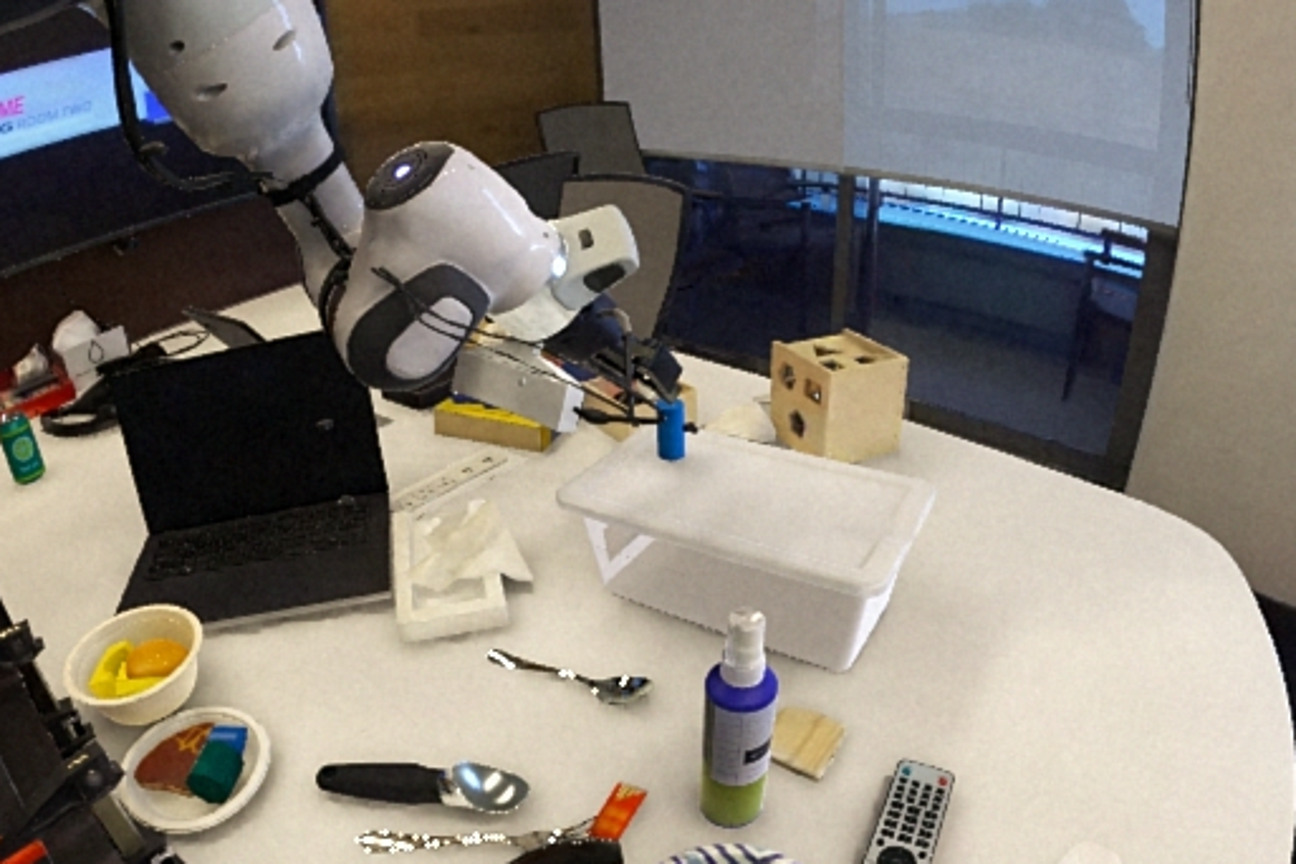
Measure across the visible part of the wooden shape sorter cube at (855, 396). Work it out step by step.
Actual size ≈ 18.8 cm
Opposite edges: (770, 388), (904, 401)
Apparent size = sqrt((904 - 770)^2 + (401 - 388)^2) = 135 px
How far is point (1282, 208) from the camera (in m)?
1.335
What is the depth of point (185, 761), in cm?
64.9
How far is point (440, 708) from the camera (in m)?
0.729
